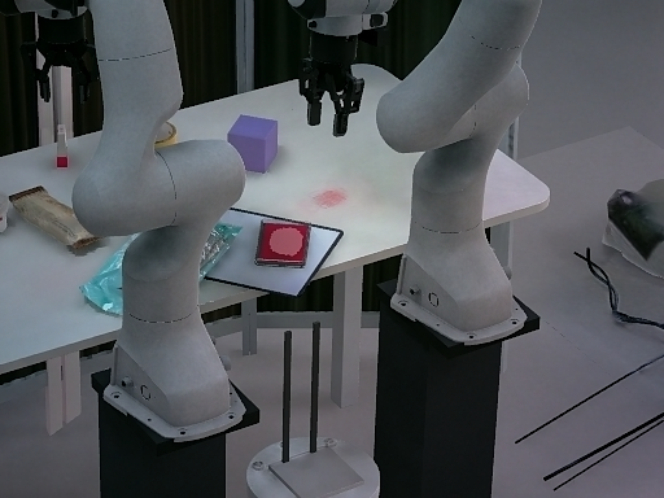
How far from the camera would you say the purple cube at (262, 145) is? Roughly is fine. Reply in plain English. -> Roughly 4.5 meters from the viewpoint.
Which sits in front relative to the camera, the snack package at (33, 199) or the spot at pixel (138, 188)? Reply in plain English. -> The spot at pixel (138, 188) is closer.
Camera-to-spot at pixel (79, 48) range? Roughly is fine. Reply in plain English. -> The depth is 4.3 meters.
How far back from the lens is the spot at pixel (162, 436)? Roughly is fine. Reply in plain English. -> It's about 3.8 meters away.
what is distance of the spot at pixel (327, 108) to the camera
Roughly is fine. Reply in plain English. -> 4.7 meters from the camera.
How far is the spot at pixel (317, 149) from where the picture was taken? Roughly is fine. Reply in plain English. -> 4.6 meters from the camera.
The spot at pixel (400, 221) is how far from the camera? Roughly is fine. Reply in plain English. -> Maybe 4.4 meters.
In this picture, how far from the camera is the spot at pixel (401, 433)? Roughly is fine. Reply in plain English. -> The camera is 4.3 meters from the spot at pixel (401, 433).
